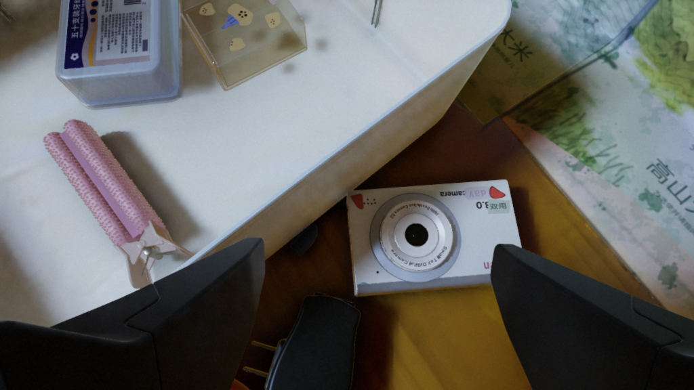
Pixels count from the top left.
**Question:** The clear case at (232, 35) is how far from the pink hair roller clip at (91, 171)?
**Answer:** 11.0 cm.

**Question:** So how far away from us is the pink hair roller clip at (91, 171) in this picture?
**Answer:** 23.0 cm.

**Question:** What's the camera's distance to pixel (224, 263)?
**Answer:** 8.5 cm.

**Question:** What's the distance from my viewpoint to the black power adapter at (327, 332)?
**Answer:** 20.6 cm.

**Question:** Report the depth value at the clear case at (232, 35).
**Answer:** 24.9 cm.

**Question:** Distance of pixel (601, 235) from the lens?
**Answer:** 24.7 cm.

